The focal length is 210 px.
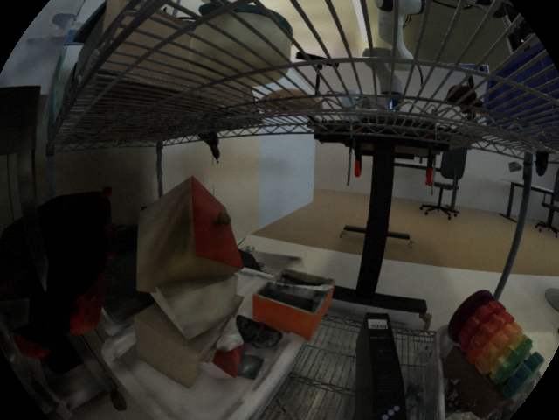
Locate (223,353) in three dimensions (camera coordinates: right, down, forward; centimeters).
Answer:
(-7.9, 20.2, 24.8)

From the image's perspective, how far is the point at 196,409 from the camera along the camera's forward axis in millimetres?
196

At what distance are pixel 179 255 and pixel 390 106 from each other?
1.349 ft

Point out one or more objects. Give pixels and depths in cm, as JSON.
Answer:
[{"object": "orange container", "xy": [309, 300], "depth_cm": 39.1}, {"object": "long black box", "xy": [374, 379], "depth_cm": 28.4}, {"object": "stacking toy", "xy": [486, 328], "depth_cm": 22.5}]

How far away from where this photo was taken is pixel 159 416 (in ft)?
0.532

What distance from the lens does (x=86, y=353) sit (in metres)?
0.246

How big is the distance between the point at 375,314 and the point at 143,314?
52.0cm

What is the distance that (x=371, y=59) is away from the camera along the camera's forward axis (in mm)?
142

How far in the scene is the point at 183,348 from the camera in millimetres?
207

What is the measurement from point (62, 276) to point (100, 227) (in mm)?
124

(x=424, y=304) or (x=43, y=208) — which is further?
(x=424, y=304)

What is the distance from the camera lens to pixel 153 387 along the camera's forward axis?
0.704 ft

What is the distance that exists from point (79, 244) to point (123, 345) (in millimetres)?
209

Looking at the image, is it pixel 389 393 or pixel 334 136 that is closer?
pixel 389 393

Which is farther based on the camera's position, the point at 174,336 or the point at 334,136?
the point at 334,136

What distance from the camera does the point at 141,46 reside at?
110 mm

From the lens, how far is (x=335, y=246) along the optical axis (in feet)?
5.091

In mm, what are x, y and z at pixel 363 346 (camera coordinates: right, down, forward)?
(203, 328, 417)
